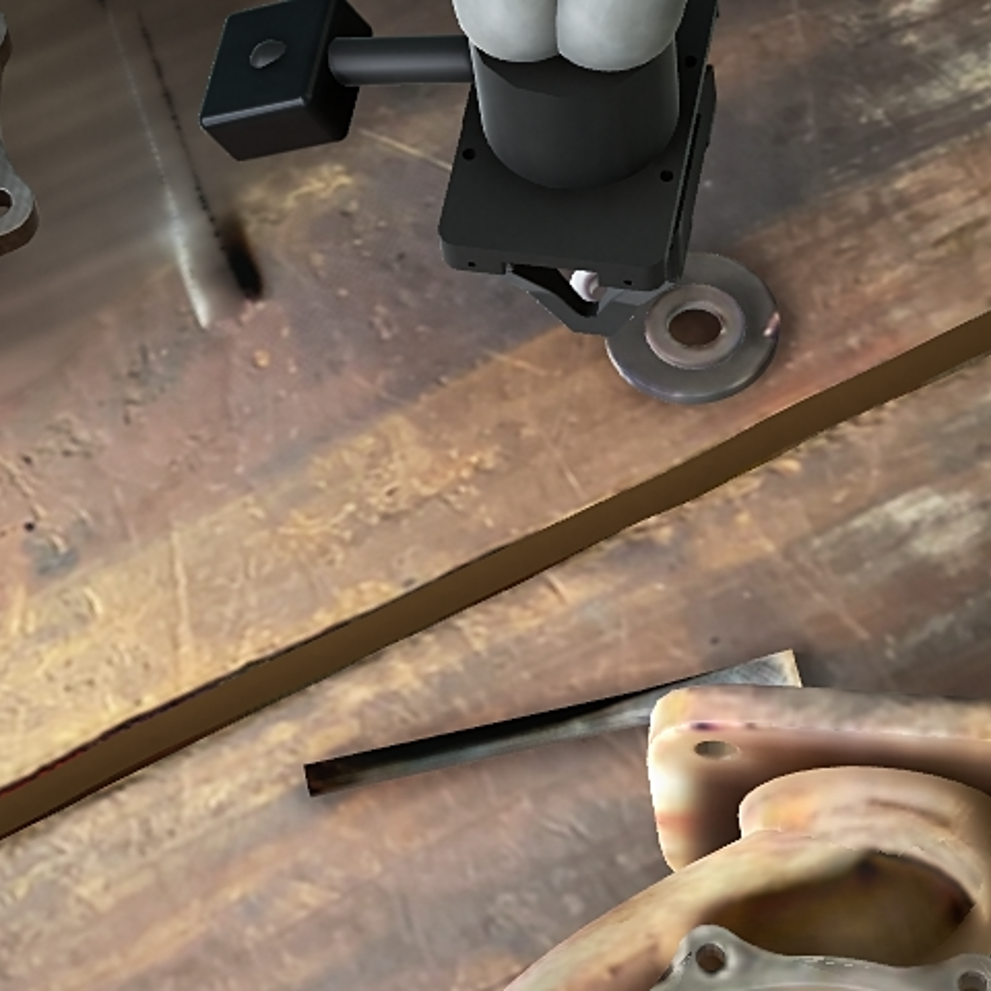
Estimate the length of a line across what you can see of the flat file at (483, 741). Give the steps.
Actual span: about 15.0 cm
Endpoints: (307, 783), (796, 668)
Span in the image = sqrt((796 - 307)^2 + (783 - 668)^2) = 502 px
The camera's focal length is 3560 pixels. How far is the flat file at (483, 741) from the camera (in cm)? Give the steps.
Depth = focal length * actual span / span in the image = 3560 * 15.0 / 502 = 106.4 cm
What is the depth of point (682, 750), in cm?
94.3
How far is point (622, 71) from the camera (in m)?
0.968
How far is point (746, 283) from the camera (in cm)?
112.8
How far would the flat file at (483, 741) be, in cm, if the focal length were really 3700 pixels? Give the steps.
Depth = focal length * actual span / span in the image = 3700 * 15.0 / 502 = 110.6 cm
